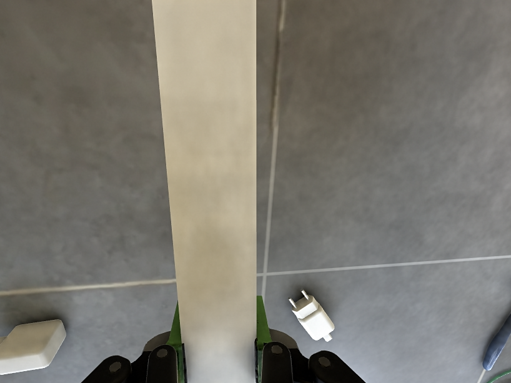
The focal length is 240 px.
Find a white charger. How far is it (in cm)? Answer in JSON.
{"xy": [24, 343], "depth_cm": 23.6}
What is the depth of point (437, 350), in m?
0.372
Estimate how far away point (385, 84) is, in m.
0.234
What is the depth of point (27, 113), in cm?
20.3
